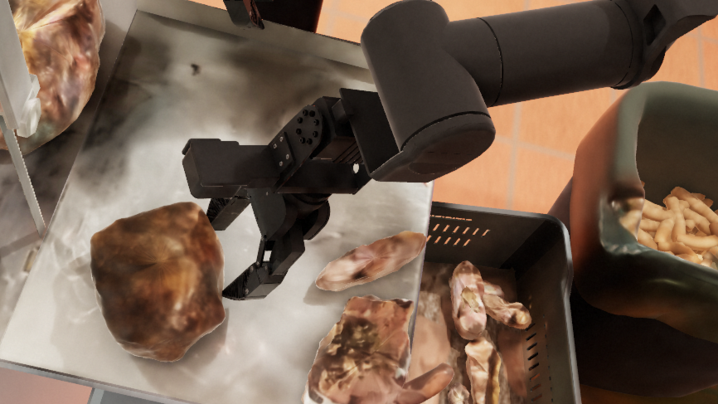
From where the picture was taken, the pinkish-brown meat slab at (352, 365) is about 32.3 inches away.
The Euclidean distance from the pinkish-brown meat slab at (352, 365) to the saw blade at (16, 158) measures 14.9 inches.
In this image, the depth of the saw blade at (16, 158) is roughly 28.5 inches.
When the spot at pixel (196, 75) and the spot at pixel (553, 374) are compared by camera distance, the farther is the spot at pixel (553, 374).
The direct distance between the spot at pixel (421, 3) and the spot at pixel (156, 250) works out to 14.5 inches.
The range from the camera to the spot at pixel (263, 114) is 38.6 inches.
The spot at pixel (41, 257) lies at roughly 33.4 inches from the camera.
